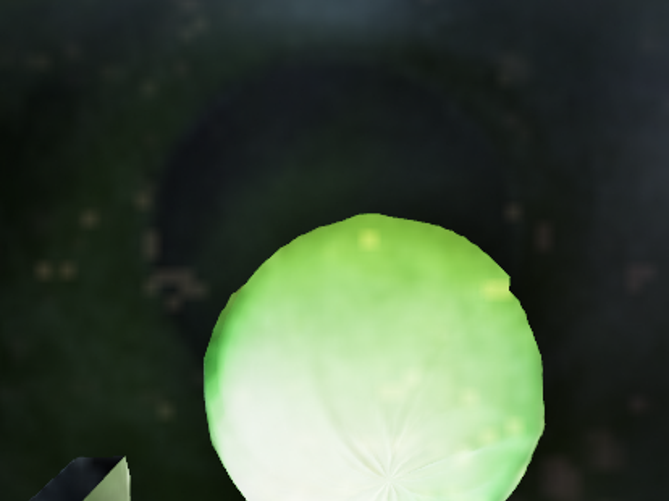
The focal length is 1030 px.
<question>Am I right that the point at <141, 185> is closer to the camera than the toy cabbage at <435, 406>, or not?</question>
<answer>No</answer>
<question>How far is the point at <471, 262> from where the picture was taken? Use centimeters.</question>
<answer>The depth is 17.2 cm.</answer>
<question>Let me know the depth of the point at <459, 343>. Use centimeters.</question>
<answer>That's 16.2 cm.</answer>
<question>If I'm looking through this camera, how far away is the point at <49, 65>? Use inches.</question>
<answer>Depth: 7.5 in.</answer>
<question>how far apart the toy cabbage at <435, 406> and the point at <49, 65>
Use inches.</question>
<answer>Close to 3.7 in.</answer>
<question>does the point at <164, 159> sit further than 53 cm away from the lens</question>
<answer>No</answer>
